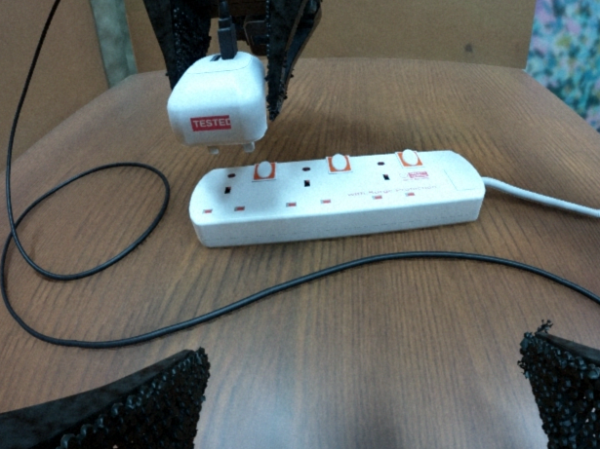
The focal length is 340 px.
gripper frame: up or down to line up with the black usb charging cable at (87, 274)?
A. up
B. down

B

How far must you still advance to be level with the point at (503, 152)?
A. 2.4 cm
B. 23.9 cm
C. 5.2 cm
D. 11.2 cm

B

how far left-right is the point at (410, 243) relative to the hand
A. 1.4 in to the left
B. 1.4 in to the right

B

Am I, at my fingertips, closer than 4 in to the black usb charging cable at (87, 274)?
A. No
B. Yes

A

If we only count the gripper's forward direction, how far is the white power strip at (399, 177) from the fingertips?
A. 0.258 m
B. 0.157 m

B

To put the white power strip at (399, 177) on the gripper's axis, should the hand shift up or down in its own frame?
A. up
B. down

A

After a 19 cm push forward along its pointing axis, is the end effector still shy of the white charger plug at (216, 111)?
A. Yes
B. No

B

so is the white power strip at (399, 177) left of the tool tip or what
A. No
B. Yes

A

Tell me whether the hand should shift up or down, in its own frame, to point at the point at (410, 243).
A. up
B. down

B

